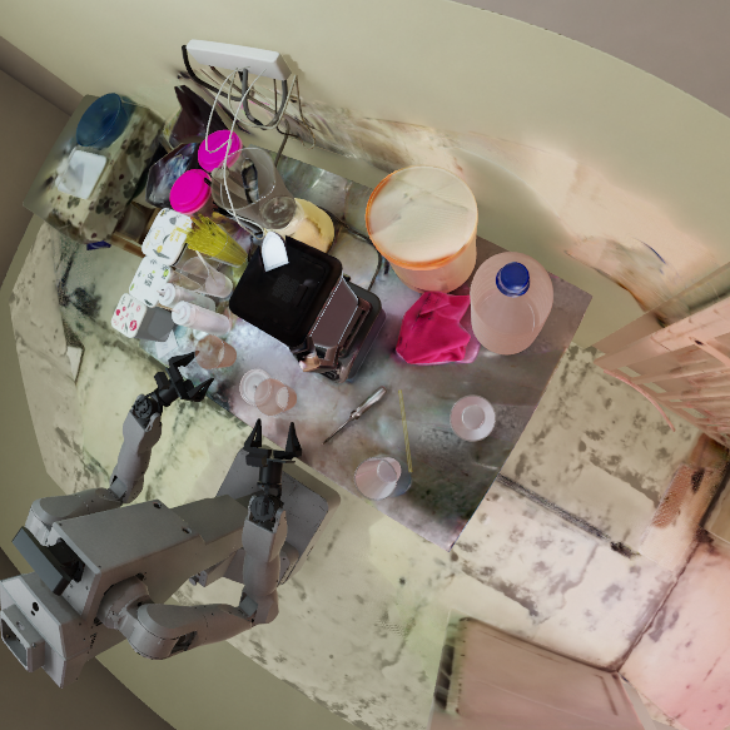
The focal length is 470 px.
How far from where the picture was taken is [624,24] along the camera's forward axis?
0.393 meters

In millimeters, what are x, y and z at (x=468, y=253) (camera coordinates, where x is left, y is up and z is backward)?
(-218, 234, -944)

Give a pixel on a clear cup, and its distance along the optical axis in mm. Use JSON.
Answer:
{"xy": [215, 286], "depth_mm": 1181}

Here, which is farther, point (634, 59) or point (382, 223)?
point (382, 223)

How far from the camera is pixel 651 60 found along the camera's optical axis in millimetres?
420

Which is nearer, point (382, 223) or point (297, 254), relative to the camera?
point (297, 254)

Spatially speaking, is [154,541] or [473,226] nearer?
[473,226]

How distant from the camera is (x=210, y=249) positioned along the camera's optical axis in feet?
3.568

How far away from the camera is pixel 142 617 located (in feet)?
2.879

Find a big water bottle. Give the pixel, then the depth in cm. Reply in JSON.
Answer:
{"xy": [515, 328], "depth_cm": 84.4}

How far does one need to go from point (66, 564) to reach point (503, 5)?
126.8cm

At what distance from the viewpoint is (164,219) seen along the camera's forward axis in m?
1.122

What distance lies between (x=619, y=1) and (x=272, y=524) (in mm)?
1256

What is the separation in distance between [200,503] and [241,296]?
3.384 feet

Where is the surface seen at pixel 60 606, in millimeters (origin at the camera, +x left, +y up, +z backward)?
(699, -554, -812)

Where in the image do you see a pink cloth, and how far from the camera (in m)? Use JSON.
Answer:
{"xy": [432, 316], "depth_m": 1.084}

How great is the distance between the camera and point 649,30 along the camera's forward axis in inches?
14.88

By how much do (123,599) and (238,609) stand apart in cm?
41.7

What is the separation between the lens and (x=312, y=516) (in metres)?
1.952

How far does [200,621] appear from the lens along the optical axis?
1005mm
